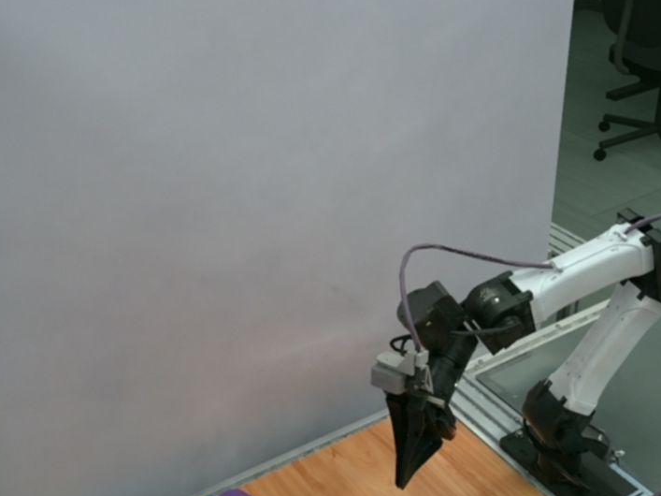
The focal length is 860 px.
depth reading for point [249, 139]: 115.3 cm.
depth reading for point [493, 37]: 130.7 cm.
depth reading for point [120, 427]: 123.7 cm.
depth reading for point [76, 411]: 118.6 cm.
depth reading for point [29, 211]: 103.3 cm.
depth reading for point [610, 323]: 119.1 cm.
